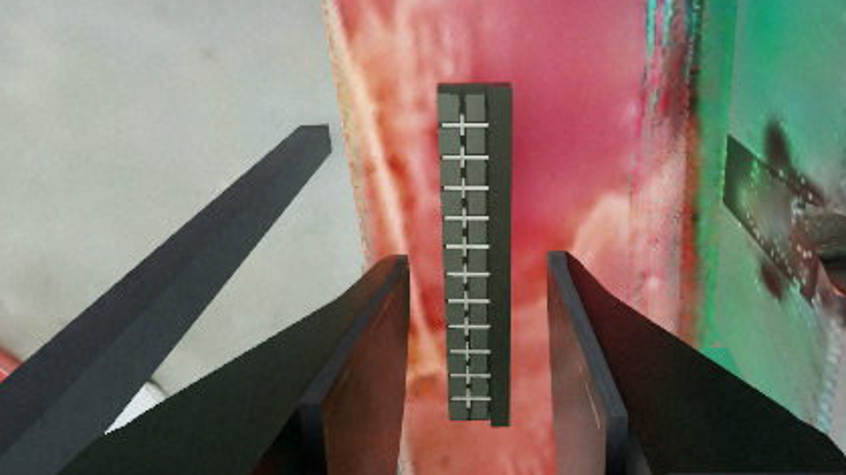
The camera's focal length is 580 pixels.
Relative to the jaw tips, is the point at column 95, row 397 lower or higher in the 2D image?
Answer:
lower
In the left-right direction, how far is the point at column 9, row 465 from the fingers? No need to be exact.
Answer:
22cm left
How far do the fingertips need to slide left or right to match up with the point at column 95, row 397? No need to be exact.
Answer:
22cm left
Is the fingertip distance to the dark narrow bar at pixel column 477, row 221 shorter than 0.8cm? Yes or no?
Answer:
no
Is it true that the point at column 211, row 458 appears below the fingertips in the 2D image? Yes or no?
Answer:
yes
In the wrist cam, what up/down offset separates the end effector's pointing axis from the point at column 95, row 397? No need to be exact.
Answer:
13cm down
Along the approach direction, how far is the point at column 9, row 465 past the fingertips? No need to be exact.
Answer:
10cm
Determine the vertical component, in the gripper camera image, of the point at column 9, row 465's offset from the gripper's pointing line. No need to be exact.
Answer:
12cm down
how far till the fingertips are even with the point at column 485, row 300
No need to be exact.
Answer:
1cm
